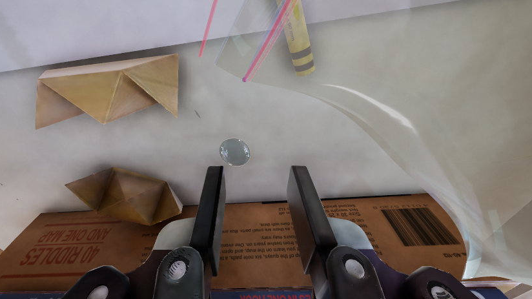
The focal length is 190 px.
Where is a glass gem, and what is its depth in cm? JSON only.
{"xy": [237, 146], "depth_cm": 10.4}
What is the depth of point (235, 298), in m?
0.10
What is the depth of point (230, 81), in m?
0.09
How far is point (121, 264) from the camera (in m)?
0.11
